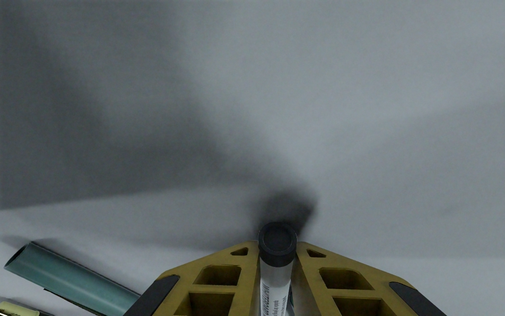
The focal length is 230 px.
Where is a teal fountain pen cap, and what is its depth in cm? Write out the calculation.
Location: (70, 285)
Endpoints: (63, 298), (79, 265)
Span in the image = √((79 − 63)² + (298 − 265)²) = 37 px
Physical span ≈ 1.6 cm
Depth = focal length × physical span ÷ span in the image = 230 × 1.6 ÷ 37 = 9.9 cm
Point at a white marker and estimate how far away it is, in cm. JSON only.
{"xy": [270, 237], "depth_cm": 7.9}
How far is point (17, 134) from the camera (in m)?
0.064
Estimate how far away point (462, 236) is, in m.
0.082
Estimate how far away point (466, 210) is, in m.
0.074
